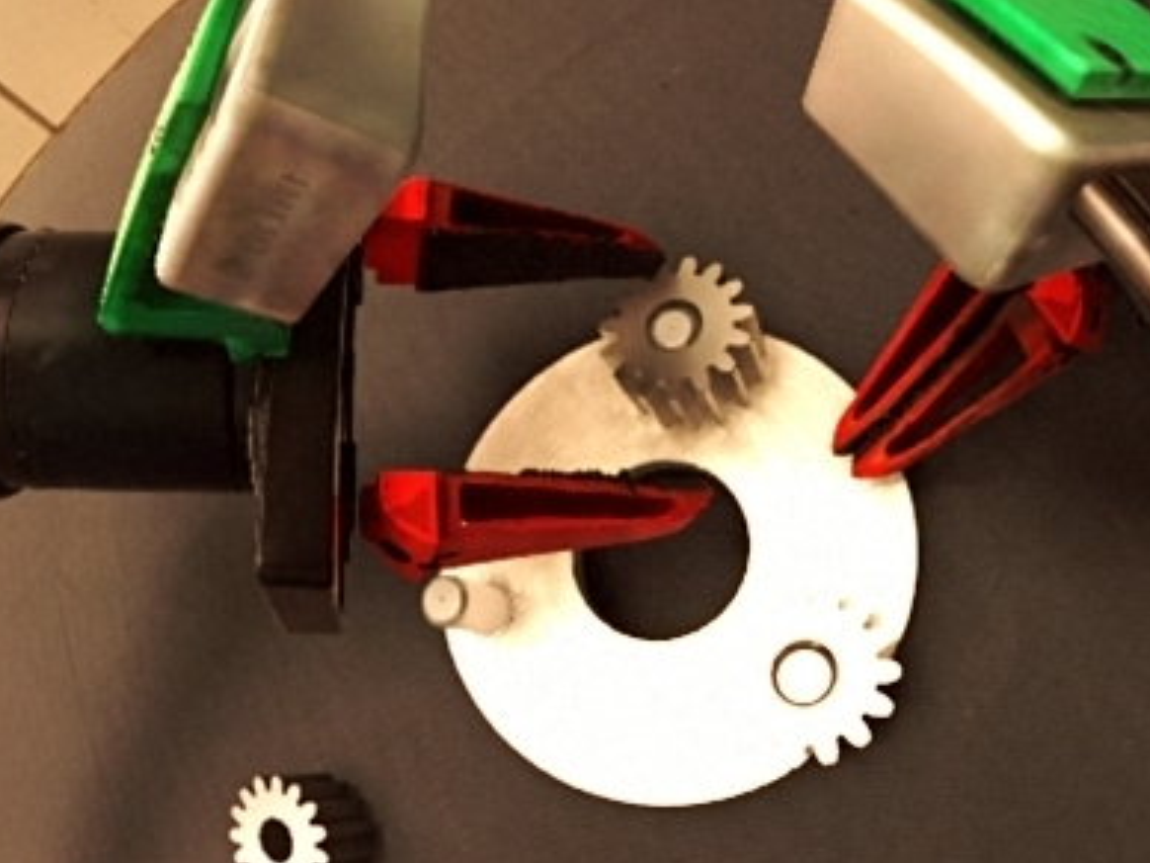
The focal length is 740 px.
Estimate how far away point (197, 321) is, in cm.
11.1
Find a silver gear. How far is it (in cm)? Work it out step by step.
Position in the image: (674, 378)
Endpoints: (613, 376), (755, 320)
Span in pixels = sqrt((755 - 613)^2 + (376 - 320)^2) = 153 px
Physical span ≈ 4.0 cm
Depth = focal length * physical span / span in pixels = 740 * 4.0 / 153 = 19.3 cm
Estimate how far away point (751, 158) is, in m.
0.24
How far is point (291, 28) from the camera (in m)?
0.07
